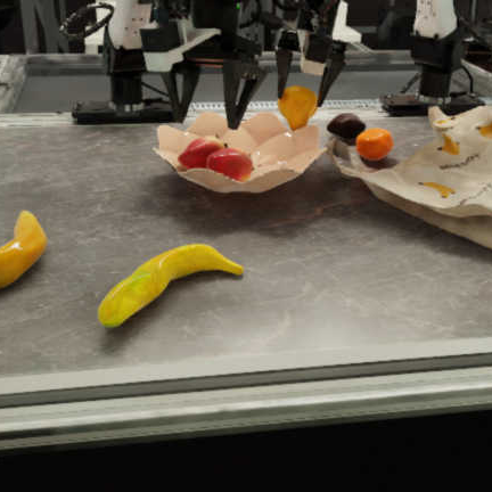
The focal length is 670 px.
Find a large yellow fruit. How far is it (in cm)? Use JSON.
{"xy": [296, 115], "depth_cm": 104.3}
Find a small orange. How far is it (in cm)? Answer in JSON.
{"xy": [376, 144], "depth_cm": 105.8}
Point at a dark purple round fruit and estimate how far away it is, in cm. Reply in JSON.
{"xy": [347, 121], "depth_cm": 115.0}
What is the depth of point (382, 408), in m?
0.642
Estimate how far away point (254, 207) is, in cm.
91.9
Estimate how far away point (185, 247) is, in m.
0.743
